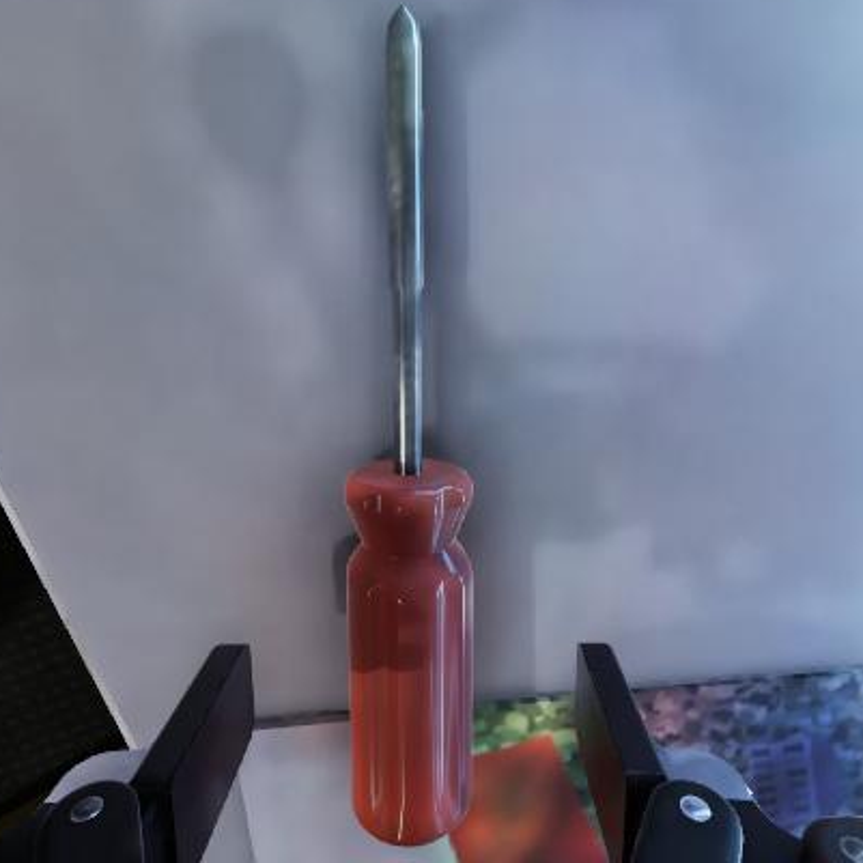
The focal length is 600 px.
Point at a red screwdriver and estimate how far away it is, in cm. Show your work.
Position in the image: (412, 513)
Edge pixels: (408, 9), (408, 847)
Size in pixels = 847 - 9 = 838 px
True size ≈ 17.9 cm
Depth = focal length × true size / size in pixels = 600 × 17.9 / 838 = 12.8 cm
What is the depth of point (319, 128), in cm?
13.2
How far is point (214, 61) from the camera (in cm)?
12.6
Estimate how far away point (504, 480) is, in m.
0.157
